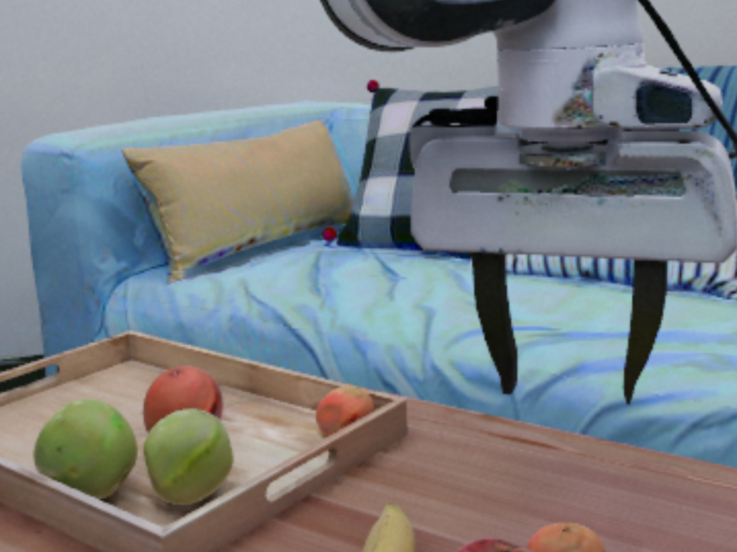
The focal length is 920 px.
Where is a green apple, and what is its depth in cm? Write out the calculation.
Pixel: (91, 466)
Opposite edges: (45, 424), (132, 467)
Size in pixels = sqrt((132 - 45)^2 + (467 - 424)^2) = 97 px
True size: about 7.8 cm
Distance from the camera = focal length * true size / size in pixels = 920 * 7.8 / 97 = 74.0 cm
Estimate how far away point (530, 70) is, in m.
0.529
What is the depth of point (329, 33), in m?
2.422
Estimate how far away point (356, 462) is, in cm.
80.6
